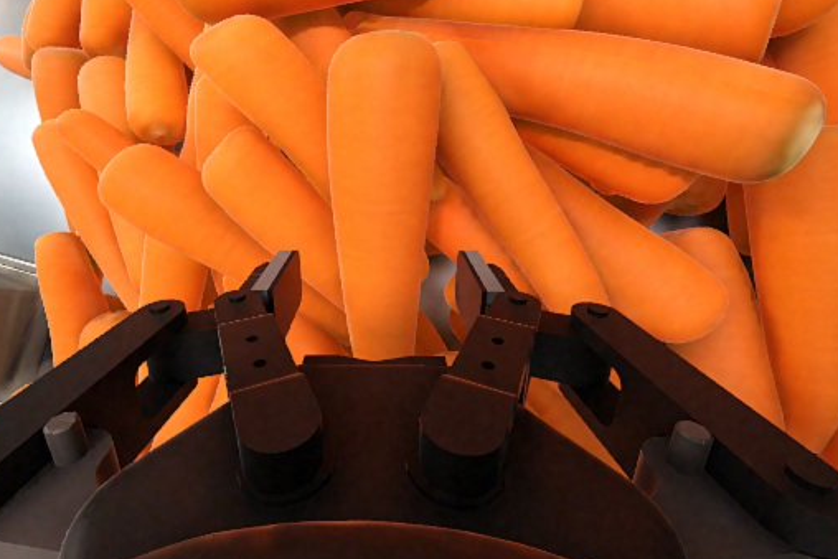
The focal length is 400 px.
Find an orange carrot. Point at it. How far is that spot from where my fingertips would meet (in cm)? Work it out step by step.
Where the fingertips would meet: at (378, 276), depth ≈ 15.3 cm
Orange carrot: at (754, 129), depth ≈ 13.9 cm
Ahead = object depth - fingertip depth = 13.9 - 15.3 = -1.4 cm
Right of the fingertips ≈ 13.0 cm
Down from the fingertips ≈ -5.2 cm
Straight-line distance = √(ahead² + right² + down²) = √((-1.4)² + 13.0² + (-5.2)²) = 14.1 cm
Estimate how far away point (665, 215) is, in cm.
25.1
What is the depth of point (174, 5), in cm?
28.5
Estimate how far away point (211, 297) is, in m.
0.32
